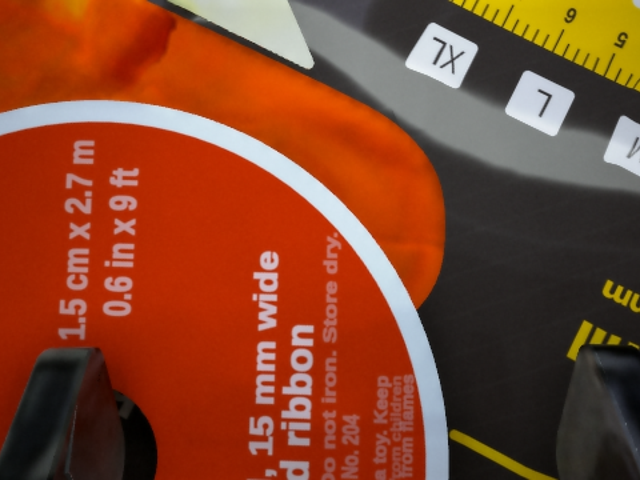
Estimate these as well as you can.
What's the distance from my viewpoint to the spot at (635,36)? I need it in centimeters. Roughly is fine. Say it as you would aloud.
fourteen centimetres
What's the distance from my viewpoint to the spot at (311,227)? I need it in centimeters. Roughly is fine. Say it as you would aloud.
eleven centimetres
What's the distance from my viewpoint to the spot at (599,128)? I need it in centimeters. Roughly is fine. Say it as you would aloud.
fourteen centimetres
